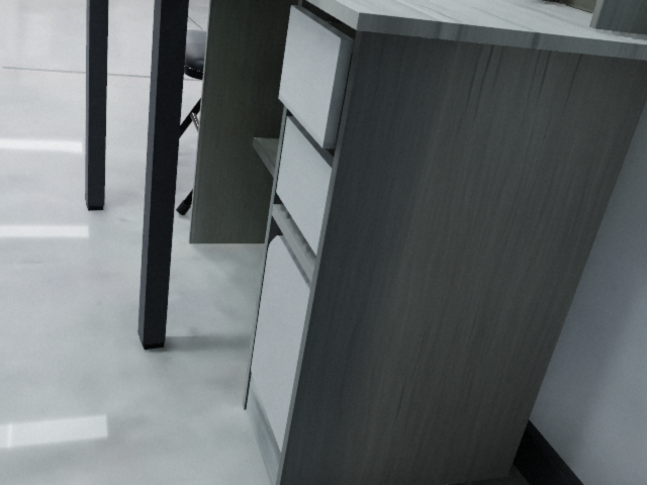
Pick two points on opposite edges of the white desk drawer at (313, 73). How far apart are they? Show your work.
Actual size ≈ 12.9 cm
Edges: (304, 128), (323, 20)
Apparent size = √((323 − 304)² + (128 − 20)²) = 110 px
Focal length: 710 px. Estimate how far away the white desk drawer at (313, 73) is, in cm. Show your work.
Distance = focal length × actual size / apparent size = 710 × 12.9 / 110 = 83.3 cm
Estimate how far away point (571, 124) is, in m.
0.88
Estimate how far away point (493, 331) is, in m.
1.01
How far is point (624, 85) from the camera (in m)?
0.87
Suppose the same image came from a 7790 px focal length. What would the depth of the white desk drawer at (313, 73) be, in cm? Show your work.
Distance = focal length × actual size / apparent size = 7790 × 12.9 / 110 = 913.6 cm
